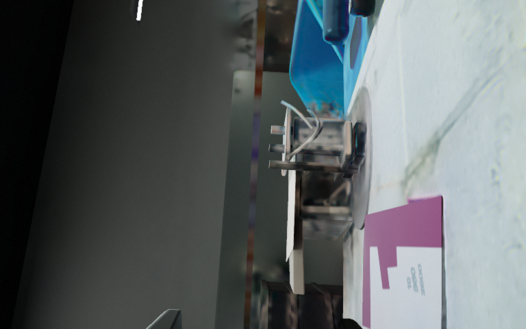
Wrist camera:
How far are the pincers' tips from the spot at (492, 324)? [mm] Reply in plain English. approx 401 mm
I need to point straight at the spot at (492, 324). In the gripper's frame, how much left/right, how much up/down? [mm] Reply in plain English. Go 188 mm right and 230 mm down.
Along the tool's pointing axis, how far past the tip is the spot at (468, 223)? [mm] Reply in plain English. 356 mm or so.
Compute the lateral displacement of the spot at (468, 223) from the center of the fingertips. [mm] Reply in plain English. It's 190 mm right.
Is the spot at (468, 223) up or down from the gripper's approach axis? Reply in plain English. The gripper should go down.
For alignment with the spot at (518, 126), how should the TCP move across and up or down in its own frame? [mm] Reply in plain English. It's 194 mm right and 67 mm down in the gripper's frame.
